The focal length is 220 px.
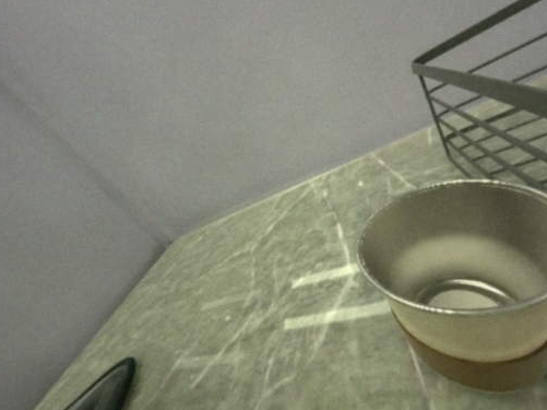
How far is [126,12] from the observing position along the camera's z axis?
0.384 meters

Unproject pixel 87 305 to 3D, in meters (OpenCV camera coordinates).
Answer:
(-0.365, 0.204, 0.461)

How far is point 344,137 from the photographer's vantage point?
0.409m

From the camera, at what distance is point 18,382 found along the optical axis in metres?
0.358

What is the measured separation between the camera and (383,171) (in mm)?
319

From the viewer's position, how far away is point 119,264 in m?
0.537

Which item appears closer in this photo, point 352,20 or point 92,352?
point 352,20

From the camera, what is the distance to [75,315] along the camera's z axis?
441 millimetres

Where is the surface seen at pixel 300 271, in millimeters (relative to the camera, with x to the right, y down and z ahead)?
(33, 76, 245)

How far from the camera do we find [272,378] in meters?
0.166

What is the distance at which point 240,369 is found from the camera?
0.620ft

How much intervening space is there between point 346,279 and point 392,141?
0.985 feet

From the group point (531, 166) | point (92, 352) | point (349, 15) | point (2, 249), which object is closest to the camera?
point (531, 166)

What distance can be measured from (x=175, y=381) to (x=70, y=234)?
16.80 inches

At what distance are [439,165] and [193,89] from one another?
16.27 inches

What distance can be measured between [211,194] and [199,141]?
12.9 centimetres

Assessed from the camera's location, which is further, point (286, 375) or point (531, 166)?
point (531, 166)

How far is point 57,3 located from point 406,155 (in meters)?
0.597

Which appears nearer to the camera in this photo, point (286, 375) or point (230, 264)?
point (286, 375)

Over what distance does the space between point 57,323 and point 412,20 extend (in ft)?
2.449

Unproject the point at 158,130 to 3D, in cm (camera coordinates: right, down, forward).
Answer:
(-23.1, -15.0, 48.8)

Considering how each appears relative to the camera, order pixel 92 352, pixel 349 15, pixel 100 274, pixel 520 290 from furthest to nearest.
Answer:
pixel 100 274 → pixel 92 352 → pixel 349 15 → pixel 520 290

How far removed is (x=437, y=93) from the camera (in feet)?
1.105
